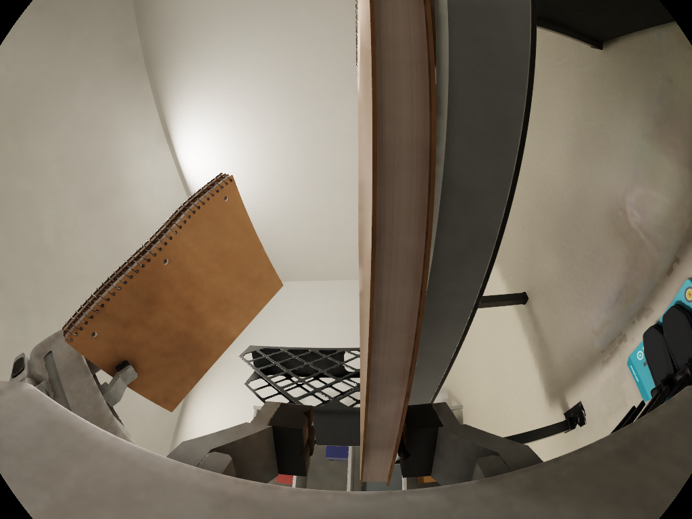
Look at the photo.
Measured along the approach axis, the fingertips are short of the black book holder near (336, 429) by 28cm.
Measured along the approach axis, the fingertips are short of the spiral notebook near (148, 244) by 14cm.
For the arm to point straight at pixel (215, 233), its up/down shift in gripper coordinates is 9cm up.
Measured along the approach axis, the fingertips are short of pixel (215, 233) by 22cm.
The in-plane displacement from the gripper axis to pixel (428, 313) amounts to 3cm right and 3cm up.
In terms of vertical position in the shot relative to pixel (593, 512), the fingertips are further up.
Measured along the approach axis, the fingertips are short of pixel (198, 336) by 22cm.
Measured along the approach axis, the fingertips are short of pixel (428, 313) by 2cm.
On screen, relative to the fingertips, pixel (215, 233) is higher.
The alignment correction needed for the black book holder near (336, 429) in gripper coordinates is 3cm left and 19cm down.
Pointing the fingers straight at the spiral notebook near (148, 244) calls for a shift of 21cm left and 7cm up.
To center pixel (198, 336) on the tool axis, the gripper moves 20cm left and 4cm down.
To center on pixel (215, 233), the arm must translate left.
